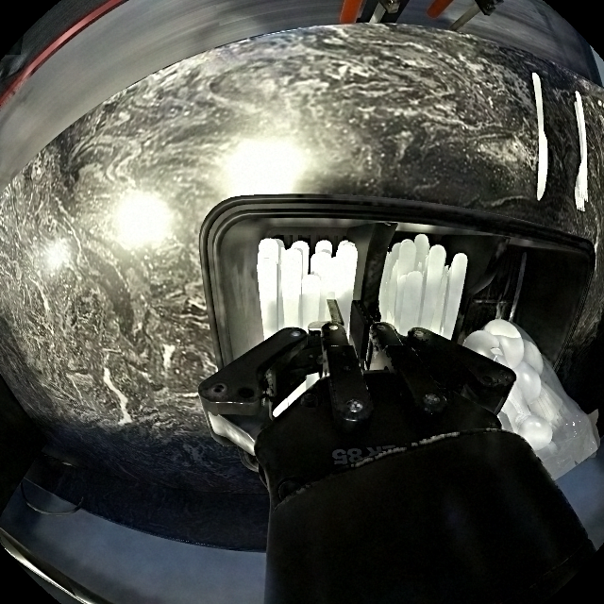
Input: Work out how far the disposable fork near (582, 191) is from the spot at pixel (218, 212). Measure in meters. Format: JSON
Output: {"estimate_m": 0.376}
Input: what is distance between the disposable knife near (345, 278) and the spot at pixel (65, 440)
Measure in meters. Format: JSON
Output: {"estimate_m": 0.675}
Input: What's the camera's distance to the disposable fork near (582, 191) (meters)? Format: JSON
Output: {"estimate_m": 0.162}
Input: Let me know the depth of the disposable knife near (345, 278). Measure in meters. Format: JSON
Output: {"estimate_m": 0.162}
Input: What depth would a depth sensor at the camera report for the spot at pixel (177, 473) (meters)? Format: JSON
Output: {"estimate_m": 0.364}
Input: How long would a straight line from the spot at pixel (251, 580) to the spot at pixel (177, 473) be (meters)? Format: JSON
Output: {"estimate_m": 0.225}
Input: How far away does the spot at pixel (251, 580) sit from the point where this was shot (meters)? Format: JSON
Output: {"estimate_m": 0.238}
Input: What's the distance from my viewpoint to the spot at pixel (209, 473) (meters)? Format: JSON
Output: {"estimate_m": 0.355}
